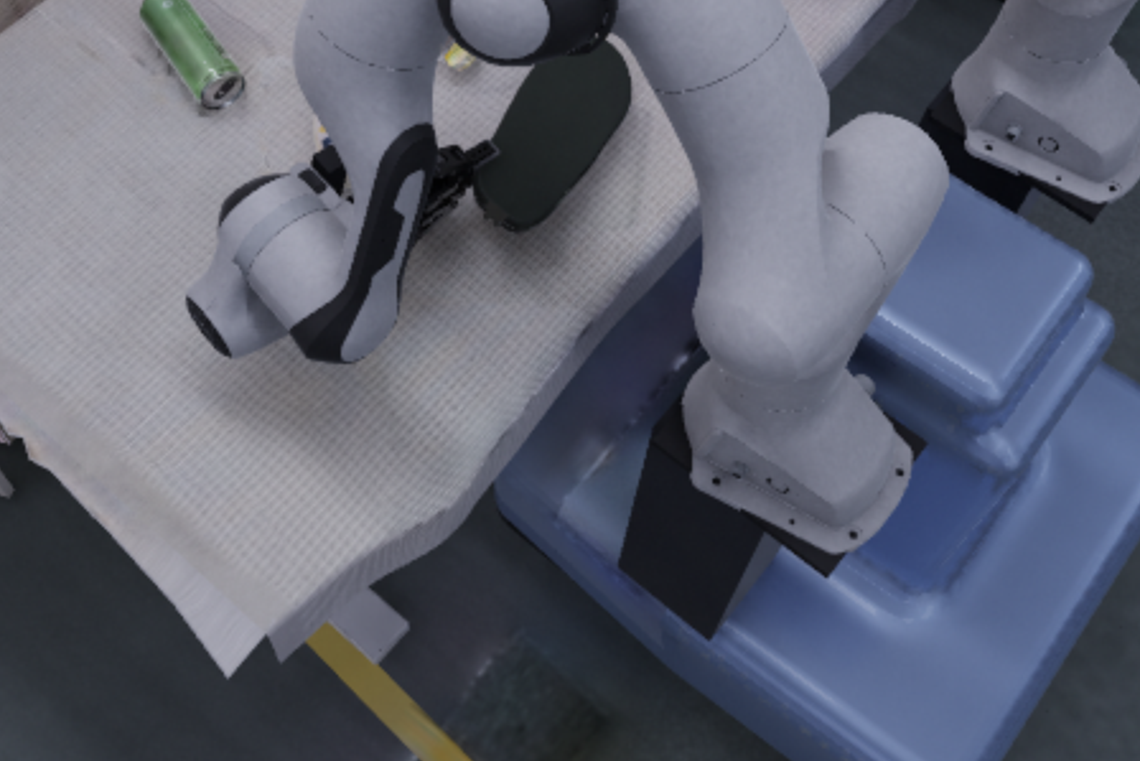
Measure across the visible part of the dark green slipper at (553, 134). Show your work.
True size ~ 10.6 cm
Edges: (509, 104), (593, 162)
Size in pixels = sqrt((593 - 509)**2 + (162 - 104)**2) = 102 px
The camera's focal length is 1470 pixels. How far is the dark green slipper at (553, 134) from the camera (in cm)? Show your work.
Depth = focal length * true size / size in pixels = 1470 * 10.6 / 102 = 152.8 cm
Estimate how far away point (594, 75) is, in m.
1.571
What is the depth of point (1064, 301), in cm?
146.7
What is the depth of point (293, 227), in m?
1.238
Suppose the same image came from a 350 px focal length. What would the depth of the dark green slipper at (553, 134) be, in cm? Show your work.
Depth = focal length * true size / size in pixels = 350 * 10.6 / 102 = 36.4 cm
